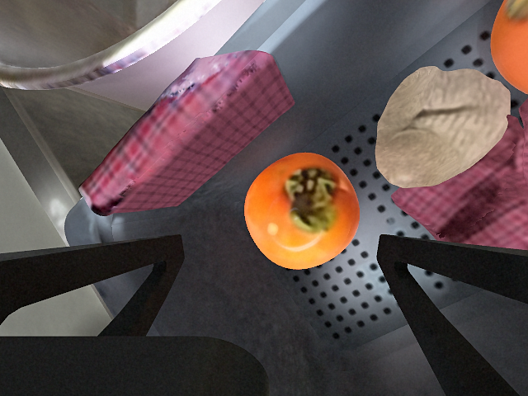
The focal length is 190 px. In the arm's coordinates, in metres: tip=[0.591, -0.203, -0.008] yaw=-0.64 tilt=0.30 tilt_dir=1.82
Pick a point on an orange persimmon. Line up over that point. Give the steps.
Orange persimmon: pixel (313, 223)
Going straight down, the gripper lands at: (289, 233)
Error right in the picture ≈ 0.015 m
Error up in the picture ≈ 0.008 m
Picture right, in the arm's axes = (cos(yaw), sin(yaw)) = (cos(-0.64), sin(-0.64)) = (0.802, -0.597)
Picture up, in the arm's axes = (-sin(yaw), cos(yaw)) = (0.597, 0.802)
Move = error right × picture right + error up × picture up = 0.015 × (0.802, -0.597) + 0.008 × (0.597, 0.802) = (0.017, -0.003) m
Target = tip + move = (0.591, -0.203) + (0.017, -0.003) = (0.608, -0.206) m
Distance to move = √(0.017² + (-0.003)²) = 0.017 m
Lined up to begin with (within 0.02 m)? 0.017 < 0.02, so yes
